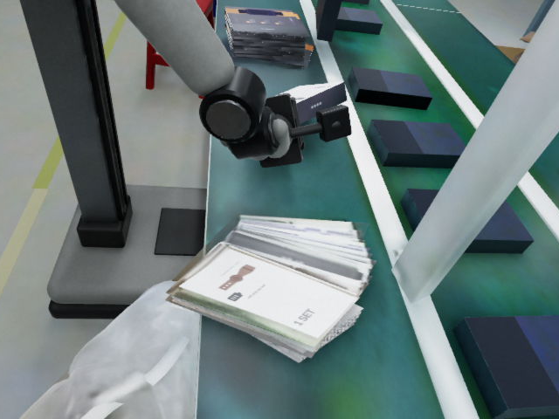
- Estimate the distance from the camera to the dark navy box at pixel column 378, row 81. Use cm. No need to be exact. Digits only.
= 92
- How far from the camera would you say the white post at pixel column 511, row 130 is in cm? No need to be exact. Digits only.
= 36
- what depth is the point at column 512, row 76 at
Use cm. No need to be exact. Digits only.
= 36
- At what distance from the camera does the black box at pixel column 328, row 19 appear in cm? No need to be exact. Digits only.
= 84
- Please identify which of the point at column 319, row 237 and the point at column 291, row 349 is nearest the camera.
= point at column 291, row 349
